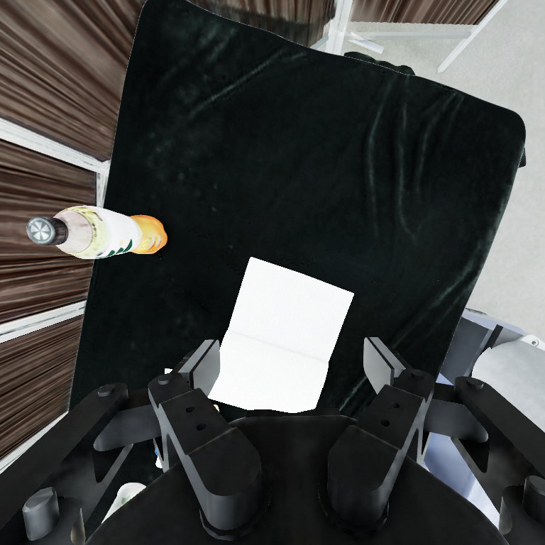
the spot at [190, 212] distance to camera (mm) = 437
the orange drink bottle at pixel [116, 230] vertical offset from gripper line, end-effector frame (mm; use signs: + is up) = 78
the spot at [77, 234] lateral offset from the fingertips (mm; positive means right) = -243
hand move to the spot at [207, 169] (mm; count right and up and forward as positive) = [-150, 193, 313]
the spot at [77, 234] forward separation from fingertips along the tool axis (mm) = 139
end effector approach offset of the orange drink bottle at pixel [116, 230] (mm) = 176
sideways offset of the orange drink bottle at pixel [116, 230] from fingertips (mm; count right as positive) = -226
the spot at [190, 212] offset from gripper (L/R) (mm; count right as positive) = -185
